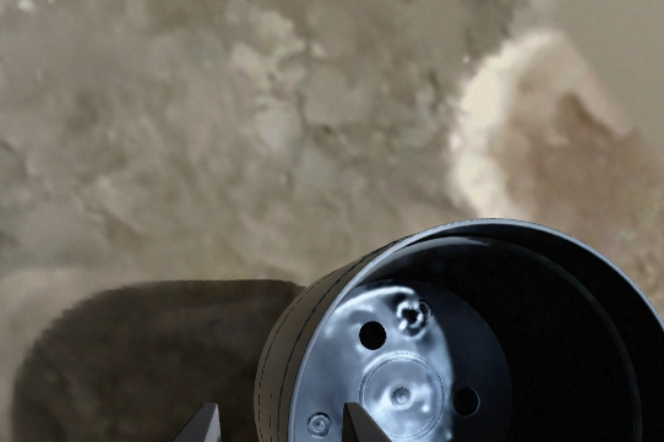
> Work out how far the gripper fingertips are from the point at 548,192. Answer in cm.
Approximately 34.2 cm.
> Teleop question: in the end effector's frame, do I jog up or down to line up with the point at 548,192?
Down.
